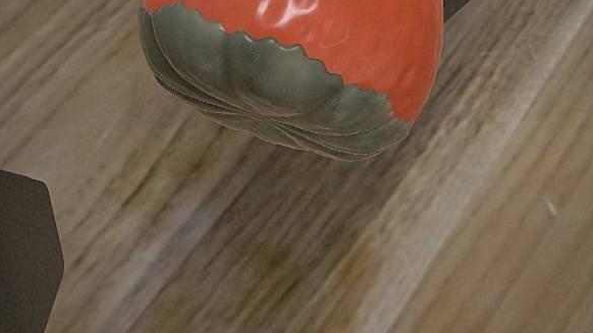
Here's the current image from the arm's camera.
Sideways distance, fingertips to the red toy strawberry at (x=311, y=40)? (Unit: millimeters) Use signs: + is right. -5
How far forward along the tool axis does the red toy strawberry at (x=311, y=40) sit relative to the gripper's fingertips? (Unit: millimeters) 33
How far is it from the fingertips to pixel (x=356, y=188)? (Unit: millimeters) 191
How far must the arm move sideways so the gripper is aligned with pixel (x=339, y=196)? (Unit: millimeters) Count right as positive. -4
So how far away from us is pixel (x=339, y=196) in this picture? (Unit: millimeters) 295
